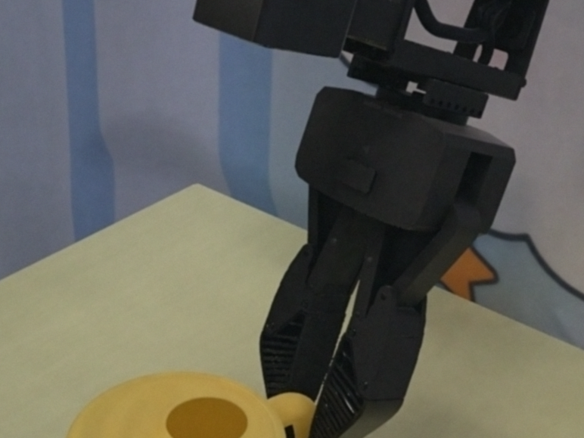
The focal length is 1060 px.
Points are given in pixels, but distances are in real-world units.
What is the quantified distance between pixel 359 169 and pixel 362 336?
0.246 feet

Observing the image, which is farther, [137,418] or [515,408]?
[515,408]

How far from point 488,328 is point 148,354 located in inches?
9.18

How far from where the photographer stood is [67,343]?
71.7 cm

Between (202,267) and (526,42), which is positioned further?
(202,267)

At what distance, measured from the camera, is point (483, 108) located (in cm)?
47.8

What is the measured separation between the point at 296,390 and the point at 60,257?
35.8 cm

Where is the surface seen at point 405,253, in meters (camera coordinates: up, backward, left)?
(-0.015, -0.477, -0.051)

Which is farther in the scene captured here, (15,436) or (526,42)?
(15,436)

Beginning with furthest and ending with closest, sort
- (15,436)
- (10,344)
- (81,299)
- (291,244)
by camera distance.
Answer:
(291,244) → (81,299) → (10,344) → (15,436)

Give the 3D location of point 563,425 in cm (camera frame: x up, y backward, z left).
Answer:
(-12.4, -65.0, -16.3)

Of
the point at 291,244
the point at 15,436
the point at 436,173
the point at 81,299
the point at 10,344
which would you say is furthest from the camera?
the point at 291,244

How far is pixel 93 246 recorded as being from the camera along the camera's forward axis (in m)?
0.83

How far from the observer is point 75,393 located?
26.34 inches

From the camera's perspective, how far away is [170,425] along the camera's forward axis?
1.667ft

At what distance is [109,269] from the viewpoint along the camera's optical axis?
2.627 ft

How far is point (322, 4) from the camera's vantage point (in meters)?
0.39

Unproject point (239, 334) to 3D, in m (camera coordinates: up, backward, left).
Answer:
(-0.080, -0.728, 0.036)

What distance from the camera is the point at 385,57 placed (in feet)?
1.42

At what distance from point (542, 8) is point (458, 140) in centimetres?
8.8

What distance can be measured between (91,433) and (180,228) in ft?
1.34

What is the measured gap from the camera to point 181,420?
1.664ft

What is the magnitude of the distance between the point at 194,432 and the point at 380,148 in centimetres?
16.6
